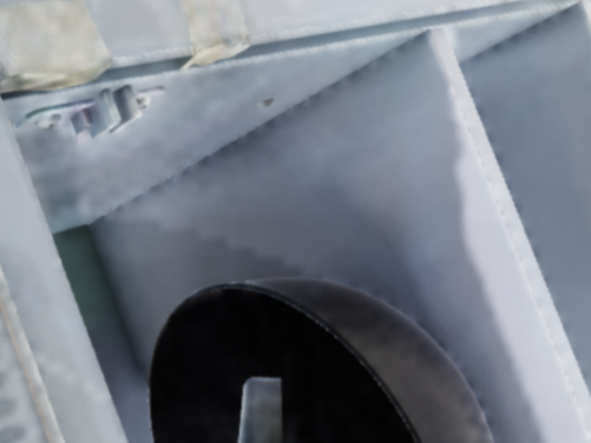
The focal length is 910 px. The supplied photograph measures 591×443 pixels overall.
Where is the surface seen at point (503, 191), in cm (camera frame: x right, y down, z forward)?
(7.6, -1.1, 33.5)

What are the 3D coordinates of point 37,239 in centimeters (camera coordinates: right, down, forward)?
(-5.8, 0.4, 20.6)

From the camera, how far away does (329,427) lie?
42.6 centimetres

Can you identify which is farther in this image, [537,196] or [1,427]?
[537,196]

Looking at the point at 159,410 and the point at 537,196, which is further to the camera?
the point at 537,196

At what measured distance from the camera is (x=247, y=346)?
0.424 metres

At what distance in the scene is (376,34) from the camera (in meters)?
0.312

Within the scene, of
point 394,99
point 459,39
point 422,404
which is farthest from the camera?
point 459,39

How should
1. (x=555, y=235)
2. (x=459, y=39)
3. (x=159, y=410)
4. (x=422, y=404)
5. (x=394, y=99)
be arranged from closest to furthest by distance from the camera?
(x=422, y=404), (x=394, y=99), (x=459, y=39), (x=159, y=410), (x=555, y=235)

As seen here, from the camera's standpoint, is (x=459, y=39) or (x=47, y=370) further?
(x=459, y=39)

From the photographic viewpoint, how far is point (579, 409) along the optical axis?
0.329 m

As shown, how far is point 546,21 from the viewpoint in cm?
42.1

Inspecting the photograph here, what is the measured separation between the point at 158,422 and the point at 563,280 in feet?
0.678

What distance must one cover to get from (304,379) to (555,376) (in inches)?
5.22

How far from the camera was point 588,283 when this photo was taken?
1.444ft

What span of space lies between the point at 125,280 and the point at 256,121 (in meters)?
0.172

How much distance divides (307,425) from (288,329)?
52 mm

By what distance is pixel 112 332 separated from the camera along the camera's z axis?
1.762ft

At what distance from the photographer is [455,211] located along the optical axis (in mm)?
346

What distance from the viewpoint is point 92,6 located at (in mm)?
231

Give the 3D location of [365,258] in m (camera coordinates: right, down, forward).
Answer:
(0.030, 0.016, 0.387)

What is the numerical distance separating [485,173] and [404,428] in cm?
12.3
